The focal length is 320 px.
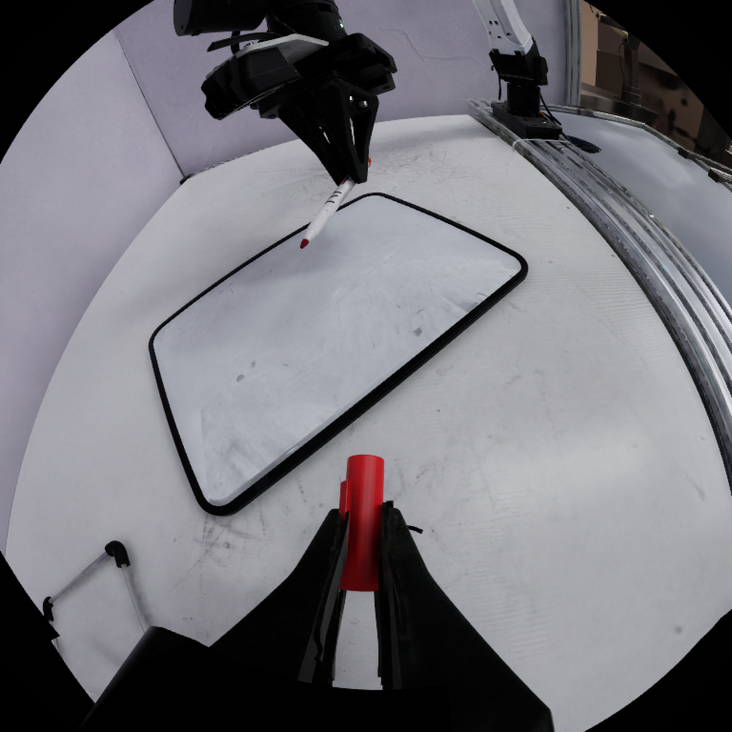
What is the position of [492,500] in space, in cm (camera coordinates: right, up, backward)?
(6.5, -7.0, -14.7)

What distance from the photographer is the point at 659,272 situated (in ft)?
0.624

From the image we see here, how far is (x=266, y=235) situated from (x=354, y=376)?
0.232 meters

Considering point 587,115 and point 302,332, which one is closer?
point 302,332

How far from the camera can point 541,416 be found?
0.165 metres

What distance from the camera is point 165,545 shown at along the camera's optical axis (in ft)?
0.520

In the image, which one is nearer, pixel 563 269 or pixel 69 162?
pixel 563 269

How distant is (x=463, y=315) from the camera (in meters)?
0.210

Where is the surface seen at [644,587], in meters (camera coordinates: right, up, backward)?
(0.150, -0.119, -0.094)

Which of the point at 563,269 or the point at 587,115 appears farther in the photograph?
the point at 587,115

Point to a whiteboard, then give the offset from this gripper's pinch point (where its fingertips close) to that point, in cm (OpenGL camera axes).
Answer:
(303, 383), offset (-3.9, 3.8, -11.1)

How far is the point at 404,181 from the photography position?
35.2cm

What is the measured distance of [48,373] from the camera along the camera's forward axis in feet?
1.051

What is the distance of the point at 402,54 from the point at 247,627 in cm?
84.0

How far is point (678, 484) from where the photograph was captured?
0.386 ft

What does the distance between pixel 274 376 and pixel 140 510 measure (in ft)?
0.476

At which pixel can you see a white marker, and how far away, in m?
[345,184], 0.201 m

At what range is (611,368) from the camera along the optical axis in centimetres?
17.0
